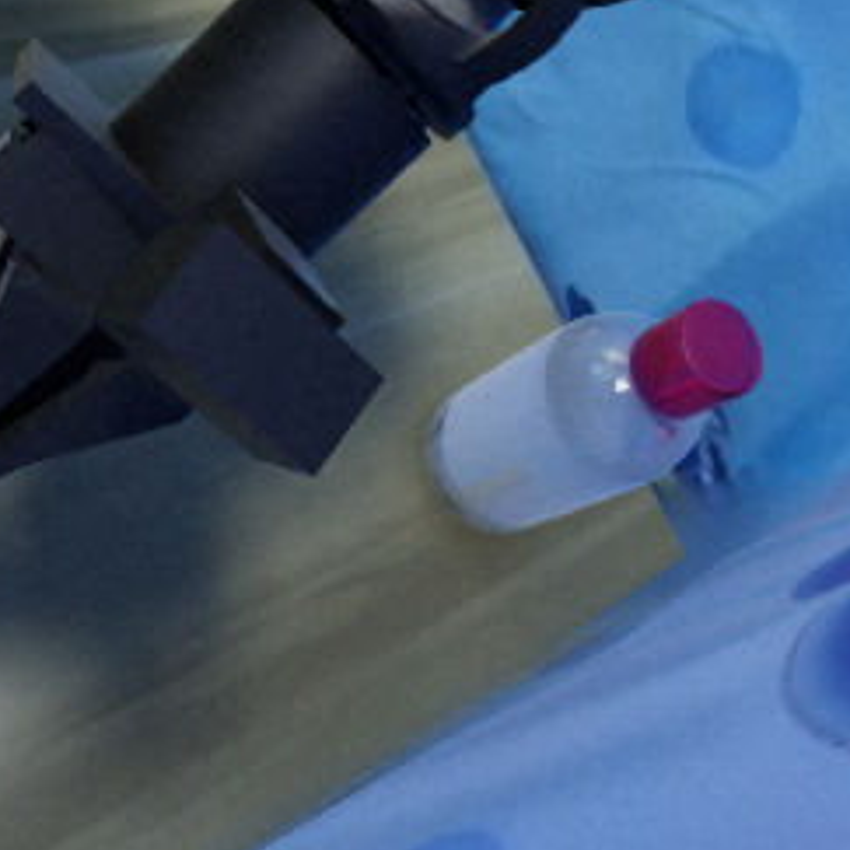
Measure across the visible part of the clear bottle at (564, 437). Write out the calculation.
Actual size ≈ 7.3 cm
Endpoints: (521, 351), (597, 503)
Size in the image = sqrt((597 - 521)^2 + (503 - 351)^2) = 170 px
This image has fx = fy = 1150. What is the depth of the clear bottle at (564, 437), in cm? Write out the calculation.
Distance = focal length * actual size / size in the image = 1150 * 7.3 / 170 = 49.4 cm
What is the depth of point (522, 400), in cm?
48.4
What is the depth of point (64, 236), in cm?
24.6
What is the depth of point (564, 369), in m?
0.465
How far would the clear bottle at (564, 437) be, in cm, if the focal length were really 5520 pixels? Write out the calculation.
Distance = focal length * actual size / size in the image = 5520 * 7.3 / 170 = 237.0 cm
